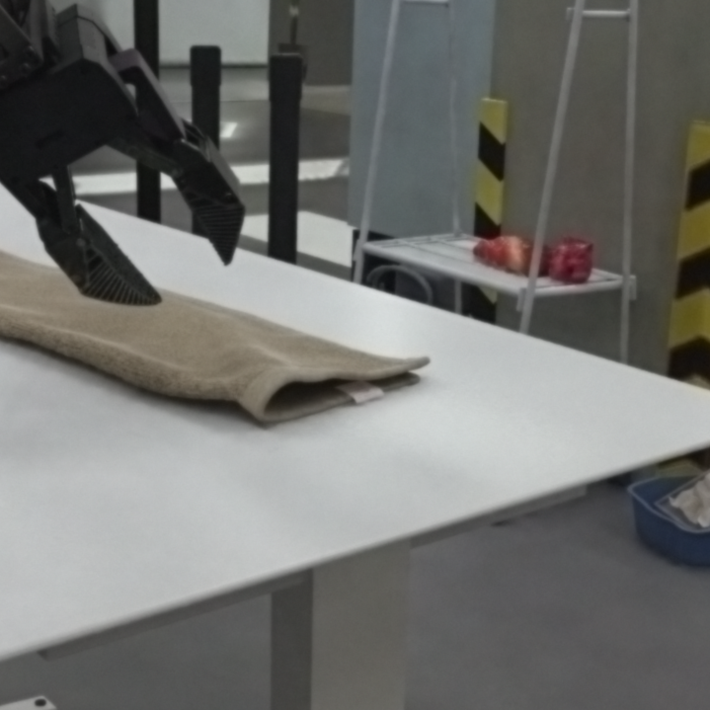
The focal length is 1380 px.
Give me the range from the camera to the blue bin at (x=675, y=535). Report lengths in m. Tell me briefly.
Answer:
The estimated depth of the blue bin at (x=675, y=535) from the camera is 2.60 m.
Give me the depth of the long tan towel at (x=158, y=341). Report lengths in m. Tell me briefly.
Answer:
The long tan towel at (x=158, y=341) lies at roughly 0.98 m from the camera.
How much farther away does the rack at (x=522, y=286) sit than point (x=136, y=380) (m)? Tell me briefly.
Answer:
The rack at (x=522, y=286) is farther from the camera than point (x=136, y=380) by 1.82 m.
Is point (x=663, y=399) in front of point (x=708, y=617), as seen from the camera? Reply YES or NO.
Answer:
YES.
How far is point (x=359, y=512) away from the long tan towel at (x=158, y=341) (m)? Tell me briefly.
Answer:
The real-world distance between point (x=359, y=512) and the long tan towel at (x=158, y=341) is approximately 0.32 m.
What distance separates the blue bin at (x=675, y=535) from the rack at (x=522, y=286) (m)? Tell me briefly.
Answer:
The Euclidean distance from the blue bin at (x=675, y=535) to the rack at (x=522, y=286) measures 0.57 m.
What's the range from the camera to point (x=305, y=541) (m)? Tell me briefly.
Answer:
Along the camera's viewing axis, point (x=305, y=541) is 0.67 m out.
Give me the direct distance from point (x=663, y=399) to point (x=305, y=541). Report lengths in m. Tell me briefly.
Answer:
The estimated distance from point (x=305, y=541) to point (x=663, y=399) is 0.34 m.
